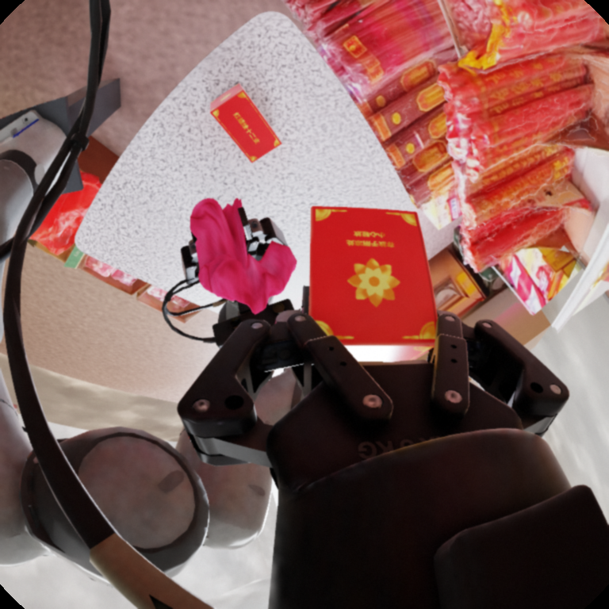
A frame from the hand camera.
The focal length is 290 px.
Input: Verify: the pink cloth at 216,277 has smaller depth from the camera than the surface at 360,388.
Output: no
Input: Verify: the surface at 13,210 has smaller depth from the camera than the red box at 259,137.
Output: yes
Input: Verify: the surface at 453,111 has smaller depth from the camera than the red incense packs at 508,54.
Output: no
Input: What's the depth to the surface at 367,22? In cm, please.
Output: 50.8 cm
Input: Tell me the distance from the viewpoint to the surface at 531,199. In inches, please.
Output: 26.6 in
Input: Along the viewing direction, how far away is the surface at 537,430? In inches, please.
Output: 3.0 in
